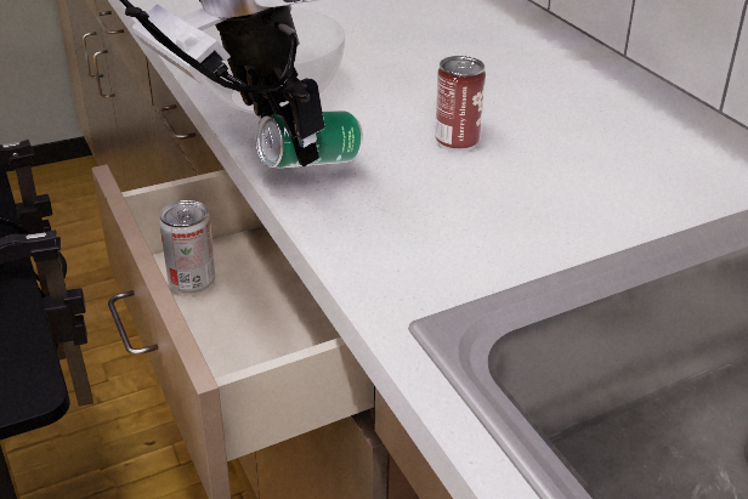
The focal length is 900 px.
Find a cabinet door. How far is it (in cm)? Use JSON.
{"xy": [63, 7], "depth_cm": 233.5}
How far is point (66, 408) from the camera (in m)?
0.762
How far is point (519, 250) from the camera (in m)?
0.931
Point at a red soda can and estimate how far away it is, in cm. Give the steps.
Position in the image: (469, 74)
Edges: (457, 151), (462, 56)
Size in the image = √((462 - 457)² + (151 - 56)²) = 95 px
Real size ≈ 11.5 cm
Depth = focal length × real size / size in the image = 900 × 11.5 / 95 = 108.9 cm
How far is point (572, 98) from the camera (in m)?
1.241
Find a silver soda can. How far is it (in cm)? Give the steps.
Position in the image: (183, 217)
Edges: (181, 200), (195, 293)
Size in the image = √((195 - 181)² + (293 - 200)²) = 94 px
Real size ≈ 11.4 cm
Depth = focal length × real size / size in the image = 900 × 11.4 / 94 = 109.1 cm
